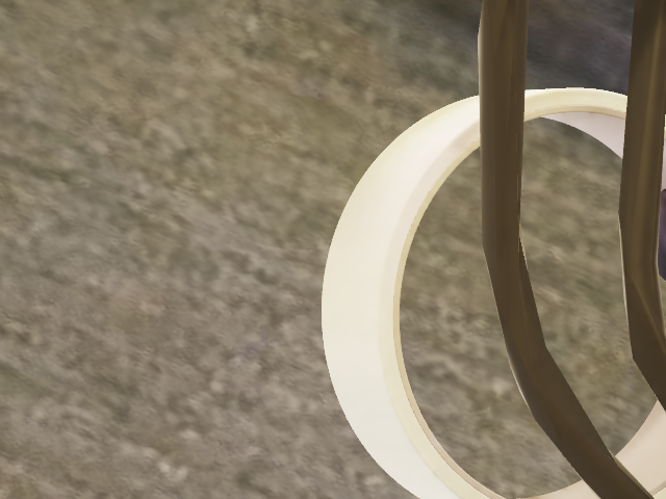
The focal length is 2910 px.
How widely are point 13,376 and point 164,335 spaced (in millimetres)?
80

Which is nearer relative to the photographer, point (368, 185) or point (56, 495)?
point (368, 185)

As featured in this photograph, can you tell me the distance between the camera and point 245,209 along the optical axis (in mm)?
1496

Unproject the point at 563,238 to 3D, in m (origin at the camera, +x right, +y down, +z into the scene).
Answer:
(0.118, -0.006, 1.495)

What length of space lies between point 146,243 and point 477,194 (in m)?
0.172

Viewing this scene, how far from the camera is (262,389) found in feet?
4.838

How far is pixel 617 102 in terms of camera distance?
558mm

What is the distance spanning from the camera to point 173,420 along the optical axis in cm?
147.0

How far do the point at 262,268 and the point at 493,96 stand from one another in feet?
3.582

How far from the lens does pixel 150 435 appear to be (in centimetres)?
146.9

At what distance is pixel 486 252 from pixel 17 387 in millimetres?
1091

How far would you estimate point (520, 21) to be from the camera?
0.403m

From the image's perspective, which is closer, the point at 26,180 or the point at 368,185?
the point at 368,185

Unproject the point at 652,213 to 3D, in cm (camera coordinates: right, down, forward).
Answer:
(4.5, -0.5, 41.0)

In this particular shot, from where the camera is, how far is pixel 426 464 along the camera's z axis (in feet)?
1.779

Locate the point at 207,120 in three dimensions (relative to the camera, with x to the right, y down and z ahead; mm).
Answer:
(-65, -67, 1507)

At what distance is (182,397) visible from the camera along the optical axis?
1.473m

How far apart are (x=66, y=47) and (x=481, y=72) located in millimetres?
1126

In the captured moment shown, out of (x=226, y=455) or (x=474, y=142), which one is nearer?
(x=474, y=142)

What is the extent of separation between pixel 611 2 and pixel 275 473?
1.000 feet

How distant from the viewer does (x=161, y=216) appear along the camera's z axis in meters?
1.495
